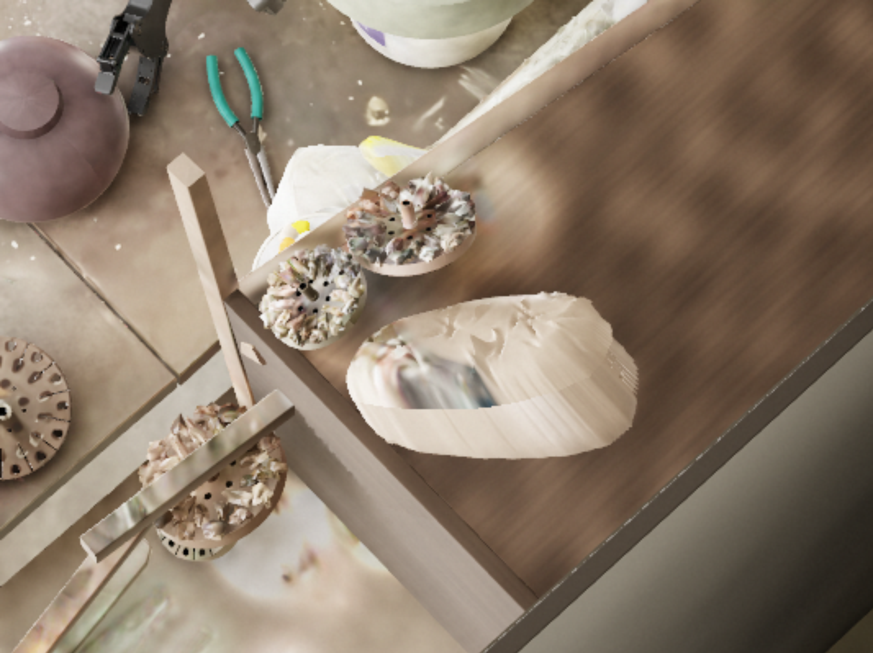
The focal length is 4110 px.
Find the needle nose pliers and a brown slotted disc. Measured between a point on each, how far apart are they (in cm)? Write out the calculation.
Needle nose pliers: at (253, 139), depth ≈ 403.0 cm
Brown slotted disc: at (9, 364), depth ≈ 390.2 cm
Difference across the image ≈ 31.3 cm
Depth difference = 403.0 - 390.2 = 12.8 cm
Total distance = sqrt(difference across the image^2 + depth difference^2) = sqrt(31.3^2 + 12.8^2) = 33.8 cm
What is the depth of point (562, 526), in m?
3.724
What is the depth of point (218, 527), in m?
3.816
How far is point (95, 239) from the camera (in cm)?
400.0
